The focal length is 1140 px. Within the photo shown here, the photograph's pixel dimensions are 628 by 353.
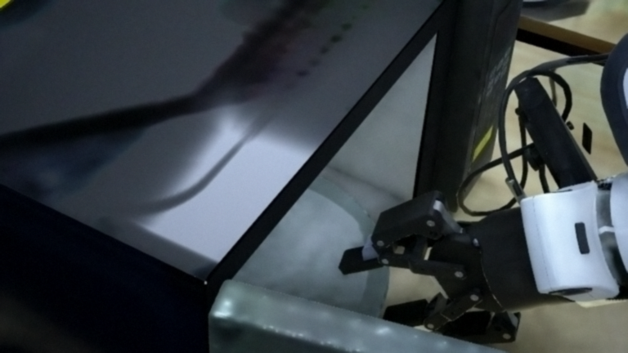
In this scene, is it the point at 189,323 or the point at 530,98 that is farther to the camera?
the point at 530,98

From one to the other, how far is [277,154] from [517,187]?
6.89 inches

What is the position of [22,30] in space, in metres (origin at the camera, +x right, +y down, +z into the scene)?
(-0.205, -0.102, 0.798)

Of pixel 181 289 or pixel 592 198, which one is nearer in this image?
pixel 181 289

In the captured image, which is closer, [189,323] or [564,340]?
[189,323]

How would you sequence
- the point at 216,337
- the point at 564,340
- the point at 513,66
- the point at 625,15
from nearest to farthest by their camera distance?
the point at 216,337, the point at 564,340, the point at 513,66, the point at 625,15

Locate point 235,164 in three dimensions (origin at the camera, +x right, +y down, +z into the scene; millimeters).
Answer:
(-49, -7, 712)

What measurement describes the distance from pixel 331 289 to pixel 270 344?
0.28 meters

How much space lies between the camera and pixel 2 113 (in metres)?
0.74

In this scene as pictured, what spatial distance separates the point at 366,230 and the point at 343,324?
331 mm

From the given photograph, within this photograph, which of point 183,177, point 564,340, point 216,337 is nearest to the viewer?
point 216,337

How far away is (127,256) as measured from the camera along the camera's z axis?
0.67 metres

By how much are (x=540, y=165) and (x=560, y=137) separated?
0.04m

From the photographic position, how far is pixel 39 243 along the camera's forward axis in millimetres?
707

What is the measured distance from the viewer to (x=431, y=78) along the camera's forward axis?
89.3cm

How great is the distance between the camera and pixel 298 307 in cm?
63.3

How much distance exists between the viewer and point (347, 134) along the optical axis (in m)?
0.76

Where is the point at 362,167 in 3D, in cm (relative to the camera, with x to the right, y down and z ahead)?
(4.3, -0.8, 99.6)

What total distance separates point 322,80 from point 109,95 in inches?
5.62

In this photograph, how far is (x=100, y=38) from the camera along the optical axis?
79.5 cm

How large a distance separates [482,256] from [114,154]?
0.27 m

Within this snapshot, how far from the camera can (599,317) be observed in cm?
96.6

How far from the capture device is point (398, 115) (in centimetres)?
93.4
